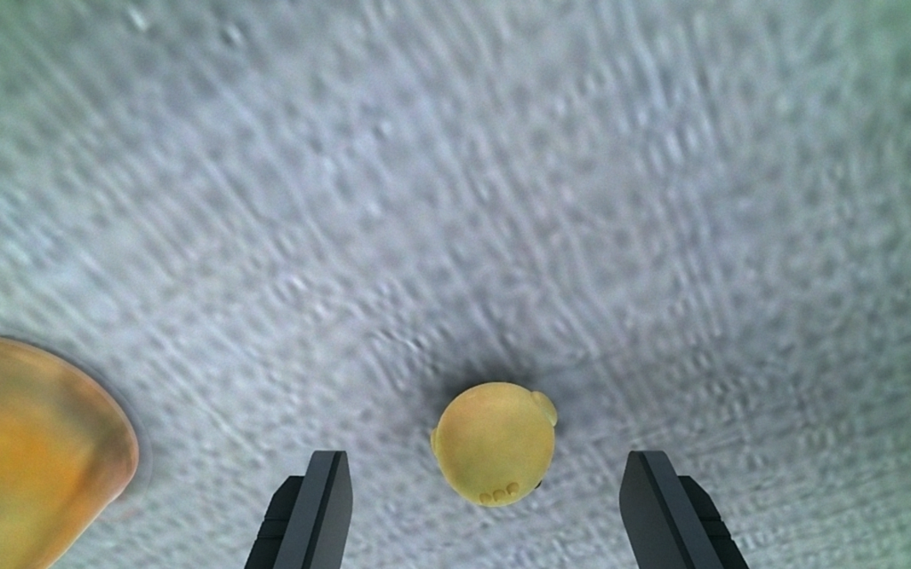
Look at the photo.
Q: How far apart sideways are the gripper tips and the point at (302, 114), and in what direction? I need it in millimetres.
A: left: 45 millimetres
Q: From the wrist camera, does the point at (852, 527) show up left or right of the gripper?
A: right
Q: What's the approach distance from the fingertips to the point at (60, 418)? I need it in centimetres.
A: 2.3 centimetres
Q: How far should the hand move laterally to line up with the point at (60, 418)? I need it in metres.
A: left: 0.122 metres
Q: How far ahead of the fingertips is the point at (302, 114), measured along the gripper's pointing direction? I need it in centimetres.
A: 4.1 centimetres
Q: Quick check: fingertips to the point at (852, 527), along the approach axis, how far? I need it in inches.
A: 1.4 inches
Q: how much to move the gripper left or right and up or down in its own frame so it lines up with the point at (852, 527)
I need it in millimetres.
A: right: 142 millimetres, then down: 71 millimetres
